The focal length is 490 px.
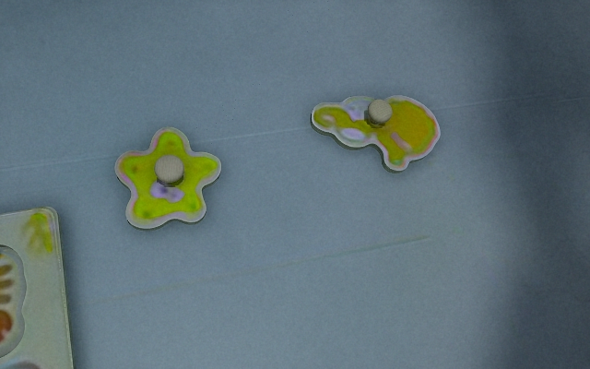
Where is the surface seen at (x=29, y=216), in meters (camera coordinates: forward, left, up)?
(0.205, 0.111, -0.013)

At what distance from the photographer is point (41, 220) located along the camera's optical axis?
20.5 cm

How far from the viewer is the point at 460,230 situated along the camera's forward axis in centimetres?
25.0

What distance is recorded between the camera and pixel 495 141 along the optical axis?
0.908 ft

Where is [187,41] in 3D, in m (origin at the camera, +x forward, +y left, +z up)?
(0.263, 0.058, 0.077)

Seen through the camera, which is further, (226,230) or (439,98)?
(439,98)

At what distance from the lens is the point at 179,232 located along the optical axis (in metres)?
0.221

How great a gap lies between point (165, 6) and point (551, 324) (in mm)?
260

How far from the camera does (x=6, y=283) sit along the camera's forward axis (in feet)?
0.646

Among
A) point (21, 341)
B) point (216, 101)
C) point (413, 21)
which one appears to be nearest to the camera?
point (21, 341)

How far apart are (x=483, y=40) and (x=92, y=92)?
0.233 metres

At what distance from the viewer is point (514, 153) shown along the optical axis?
0.276 metres

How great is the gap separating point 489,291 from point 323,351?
0.090m

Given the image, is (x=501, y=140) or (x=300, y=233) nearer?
(x=300, y=233)

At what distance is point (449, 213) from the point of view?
25.2cm

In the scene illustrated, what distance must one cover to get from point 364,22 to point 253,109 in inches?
3.72

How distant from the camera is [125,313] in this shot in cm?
20.4

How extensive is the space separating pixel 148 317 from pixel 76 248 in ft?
0.143

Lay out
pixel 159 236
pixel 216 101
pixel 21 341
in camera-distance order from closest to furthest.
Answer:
pixel 21 341 → pixel 159 236 → pixel 216 101

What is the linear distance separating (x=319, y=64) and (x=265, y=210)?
0.094 m

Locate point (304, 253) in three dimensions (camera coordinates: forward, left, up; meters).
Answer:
(0.229, -0.005, -0.032)

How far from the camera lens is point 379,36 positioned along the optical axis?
0.291 meters
